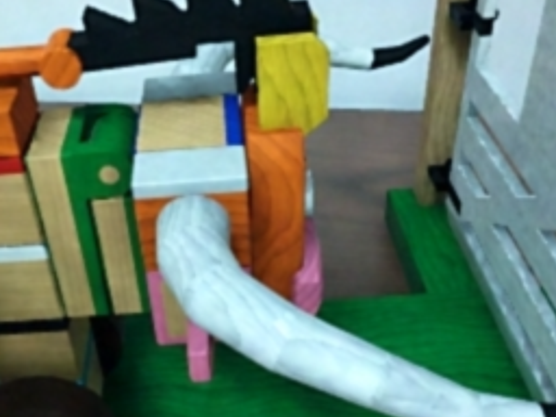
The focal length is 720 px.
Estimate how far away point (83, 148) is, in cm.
21.0
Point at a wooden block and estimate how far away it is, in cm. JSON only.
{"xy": [190, 118], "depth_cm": 21.8}
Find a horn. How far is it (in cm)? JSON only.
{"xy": [200, 233], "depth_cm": 17.8}
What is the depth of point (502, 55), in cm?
49.9
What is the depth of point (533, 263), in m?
0.27
